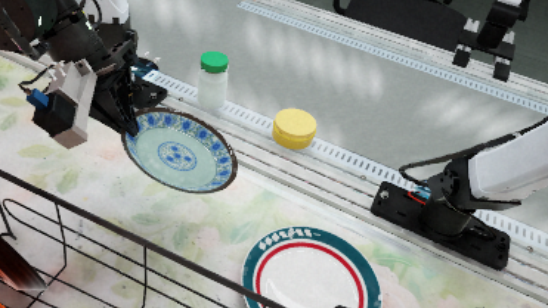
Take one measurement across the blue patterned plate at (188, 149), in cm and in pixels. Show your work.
Actual size ≈ 13.6 cm
Opposite edges: (139, 130), (234, 178)
Size in the image = √((234 − 139)² + (178 − 130)²) = 106 px
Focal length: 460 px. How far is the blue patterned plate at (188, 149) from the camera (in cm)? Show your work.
Depth = focal length × actual size / size in the image = 460 × 13.6 / 106 = 59.0 cm
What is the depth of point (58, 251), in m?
0.604
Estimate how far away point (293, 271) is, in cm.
61.2
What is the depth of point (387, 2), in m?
1.932
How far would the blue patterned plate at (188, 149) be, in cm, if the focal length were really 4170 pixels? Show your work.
Depth = focal length × actual size / size in the image = 4170 × 13.6 / 106 = 535.0 cm
